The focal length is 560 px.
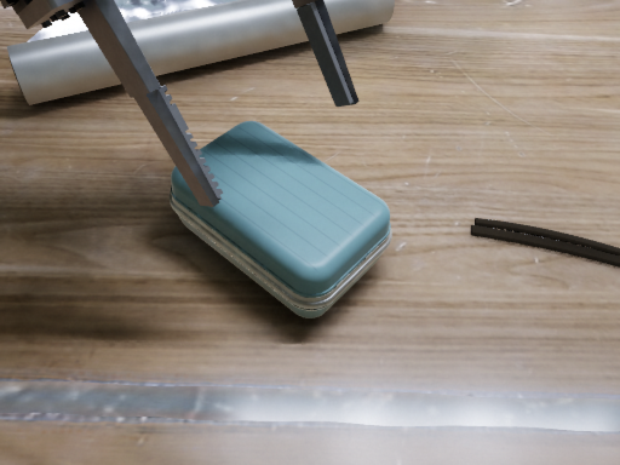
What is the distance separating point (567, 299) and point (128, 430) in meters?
0.25

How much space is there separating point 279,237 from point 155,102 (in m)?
0.09

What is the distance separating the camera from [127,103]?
0.42 meters

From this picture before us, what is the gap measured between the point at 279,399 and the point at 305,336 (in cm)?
3.8

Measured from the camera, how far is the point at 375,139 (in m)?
0.41

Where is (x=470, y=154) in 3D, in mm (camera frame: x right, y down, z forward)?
(115, -56, 402)

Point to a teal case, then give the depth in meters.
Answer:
[234,256], 0.305 meters

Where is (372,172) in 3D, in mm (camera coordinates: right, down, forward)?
(43, -41, 386)

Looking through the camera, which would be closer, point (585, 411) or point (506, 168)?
point (585, 411)

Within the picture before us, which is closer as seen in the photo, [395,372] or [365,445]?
[365,445]

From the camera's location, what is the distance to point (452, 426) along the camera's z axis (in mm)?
275

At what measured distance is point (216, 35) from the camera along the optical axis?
43.0 cm

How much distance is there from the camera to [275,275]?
11.35 inches

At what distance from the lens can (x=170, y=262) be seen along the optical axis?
331 millimetres

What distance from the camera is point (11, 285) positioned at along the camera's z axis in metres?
0.32

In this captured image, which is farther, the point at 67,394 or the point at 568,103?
the point at 568,103

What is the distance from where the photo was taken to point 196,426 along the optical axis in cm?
27.0

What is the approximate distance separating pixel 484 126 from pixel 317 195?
18.4 cm
